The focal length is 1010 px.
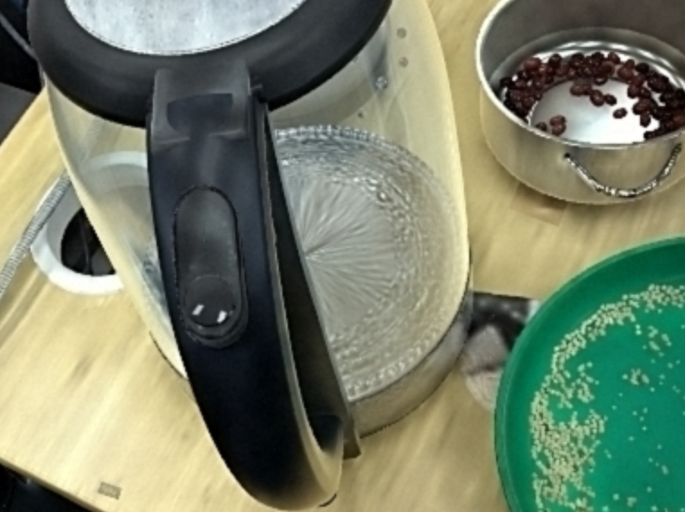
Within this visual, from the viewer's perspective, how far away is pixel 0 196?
1.882 ft

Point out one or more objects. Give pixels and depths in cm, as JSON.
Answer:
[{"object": "clear glass kettle", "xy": [306, 261], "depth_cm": 34.4}, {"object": "silver pot", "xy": [574, 9], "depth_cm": 55.0}]

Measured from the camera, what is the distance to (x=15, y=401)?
502 mm

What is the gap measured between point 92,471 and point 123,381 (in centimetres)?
4.8

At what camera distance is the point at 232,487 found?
46.5cm

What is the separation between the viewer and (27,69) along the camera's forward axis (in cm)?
173.7

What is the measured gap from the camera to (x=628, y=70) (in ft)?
1.800

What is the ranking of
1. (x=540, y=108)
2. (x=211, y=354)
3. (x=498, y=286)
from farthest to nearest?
(x=540, y=108), (x=498, y=286), (x=211, y=354)

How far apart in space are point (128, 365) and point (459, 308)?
17.1 centimetres

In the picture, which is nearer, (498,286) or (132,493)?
(132,493)

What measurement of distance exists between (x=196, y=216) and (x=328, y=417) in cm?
17.2

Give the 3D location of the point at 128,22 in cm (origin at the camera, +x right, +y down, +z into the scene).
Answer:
(-6.4, -7.0, 29.9)

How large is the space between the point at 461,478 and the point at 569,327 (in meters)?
0.082

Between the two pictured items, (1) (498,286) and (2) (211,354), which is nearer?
(2) (211,354)

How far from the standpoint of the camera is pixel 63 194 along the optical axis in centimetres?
55.1

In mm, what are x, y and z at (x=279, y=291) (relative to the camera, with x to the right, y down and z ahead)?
(-18, 10, 282)

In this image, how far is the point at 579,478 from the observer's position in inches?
16.49

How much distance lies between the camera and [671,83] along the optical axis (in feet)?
1.799
